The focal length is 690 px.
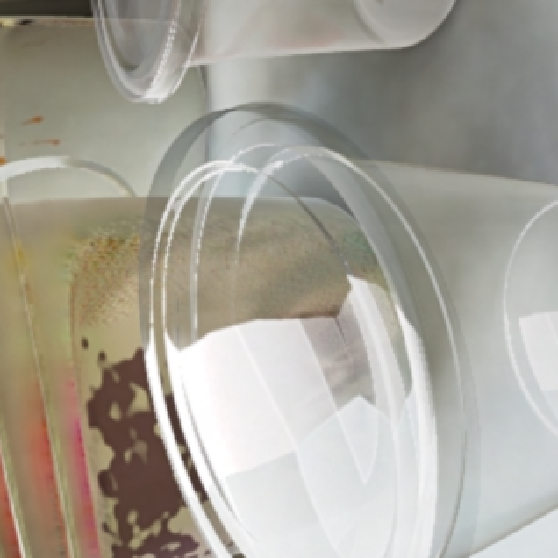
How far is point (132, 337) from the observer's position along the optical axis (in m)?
0.231

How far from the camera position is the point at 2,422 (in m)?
0.200

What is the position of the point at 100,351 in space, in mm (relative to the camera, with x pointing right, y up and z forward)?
(-60, -24, 224)

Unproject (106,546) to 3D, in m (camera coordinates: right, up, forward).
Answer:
(-0.062, -0.096, 0.227)

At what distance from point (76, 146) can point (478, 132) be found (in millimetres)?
278

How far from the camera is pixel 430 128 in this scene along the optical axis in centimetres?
25.8

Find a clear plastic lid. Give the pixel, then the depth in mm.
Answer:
(300, 279), 123 mm

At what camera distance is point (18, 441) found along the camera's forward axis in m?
0.206

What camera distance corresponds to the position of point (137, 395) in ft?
0.741

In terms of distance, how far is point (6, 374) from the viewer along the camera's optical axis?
0.209 metres

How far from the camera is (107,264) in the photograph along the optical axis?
0.243 m

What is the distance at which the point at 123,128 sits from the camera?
43.9 cm
